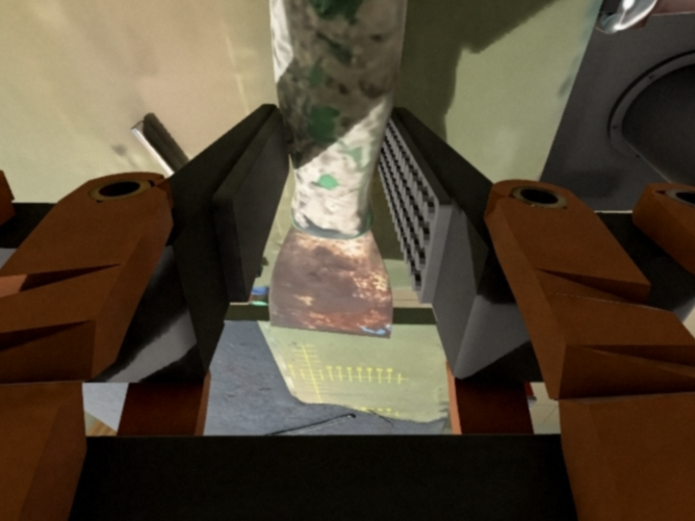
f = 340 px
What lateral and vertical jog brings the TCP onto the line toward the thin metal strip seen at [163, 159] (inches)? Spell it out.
Four inches to the left, then one inch down.

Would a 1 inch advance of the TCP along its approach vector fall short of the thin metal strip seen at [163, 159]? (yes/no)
Yes.

